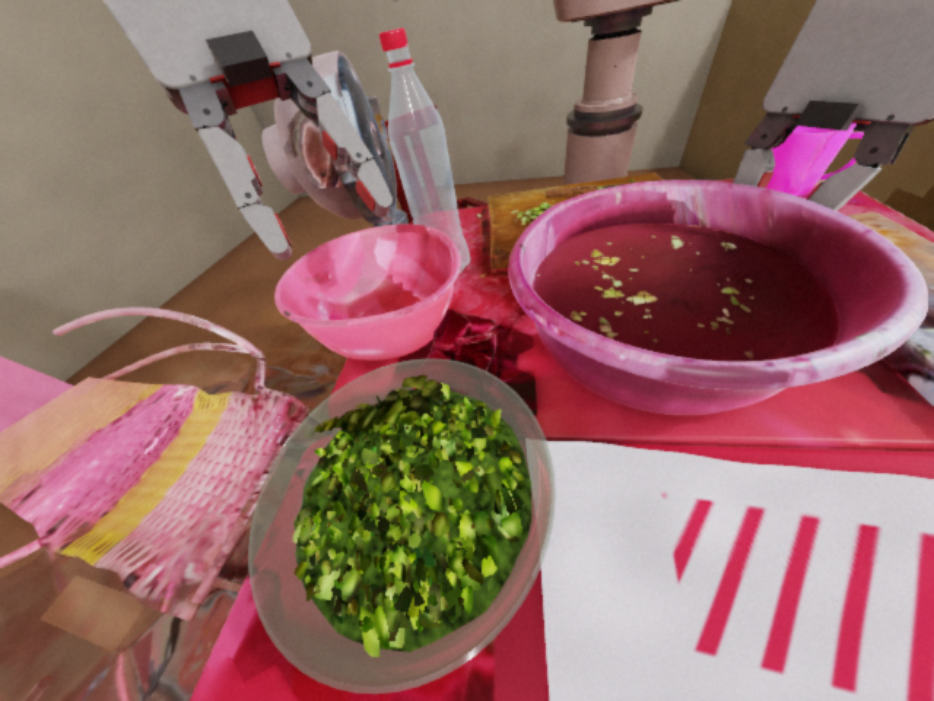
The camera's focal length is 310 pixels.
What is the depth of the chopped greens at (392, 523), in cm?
23.9
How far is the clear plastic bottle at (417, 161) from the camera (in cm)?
43.8
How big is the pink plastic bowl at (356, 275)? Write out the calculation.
Actual size: about 22.7 cm
Opposite edges: (274, 292), (452, 292)
Size in the image = 452 - 274 = 178 px
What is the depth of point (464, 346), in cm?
38.0
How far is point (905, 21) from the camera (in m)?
0.29
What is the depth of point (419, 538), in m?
0.24
